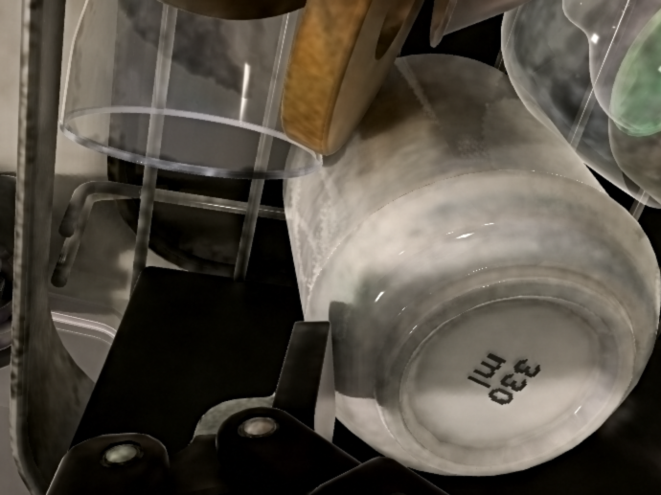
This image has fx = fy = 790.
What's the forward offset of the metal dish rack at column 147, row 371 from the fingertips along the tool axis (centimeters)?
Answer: Still 2 cm.
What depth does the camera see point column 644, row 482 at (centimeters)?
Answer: 21 cm or so.
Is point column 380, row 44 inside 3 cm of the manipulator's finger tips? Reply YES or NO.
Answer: NO
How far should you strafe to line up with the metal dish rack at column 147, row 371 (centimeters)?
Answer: It's 9 cm left.
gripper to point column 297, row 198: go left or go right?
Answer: left
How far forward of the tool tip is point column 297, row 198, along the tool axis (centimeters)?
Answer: 4 cm ahead.
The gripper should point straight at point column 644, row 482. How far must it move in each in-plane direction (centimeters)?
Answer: 4 cm right and 6 cm down to line up with point column 644, row 482.
